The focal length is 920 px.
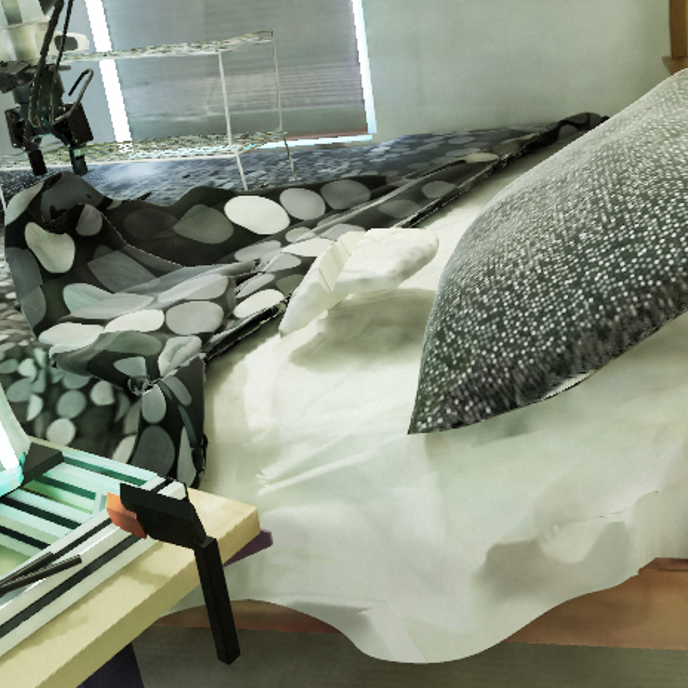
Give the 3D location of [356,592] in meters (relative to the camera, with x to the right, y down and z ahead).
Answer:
(0.016, 0.307, 1.146)

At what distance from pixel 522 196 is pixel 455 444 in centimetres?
34.0

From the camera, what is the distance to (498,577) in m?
1.084

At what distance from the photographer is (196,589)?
3.970 feet

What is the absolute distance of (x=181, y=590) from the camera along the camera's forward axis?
818 millimetres

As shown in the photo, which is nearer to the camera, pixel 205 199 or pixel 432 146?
pixel 205 199

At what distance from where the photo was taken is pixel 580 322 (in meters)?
0.928

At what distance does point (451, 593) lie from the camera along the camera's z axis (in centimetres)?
110.8

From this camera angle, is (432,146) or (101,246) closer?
(101,246)

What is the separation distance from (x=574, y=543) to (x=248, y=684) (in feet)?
3.072

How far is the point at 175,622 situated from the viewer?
4.105ft

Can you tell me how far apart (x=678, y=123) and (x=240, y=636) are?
1323 millimetres

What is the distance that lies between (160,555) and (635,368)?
567 millimetres

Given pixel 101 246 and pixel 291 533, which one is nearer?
pixel 291 533

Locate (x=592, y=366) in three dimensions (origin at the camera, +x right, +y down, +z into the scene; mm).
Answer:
(262, 24, 953)

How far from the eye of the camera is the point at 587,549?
1037 millimetres

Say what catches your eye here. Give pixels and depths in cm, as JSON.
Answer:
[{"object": "black speckled pillow", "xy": [607, 239], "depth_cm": 93.4}, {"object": "white wire shelf rack", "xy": [175, 140], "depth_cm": 198.3}, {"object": "white crumpled cloth", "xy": [386, 261], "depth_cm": 114.8}]

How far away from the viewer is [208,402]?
47.54 inches
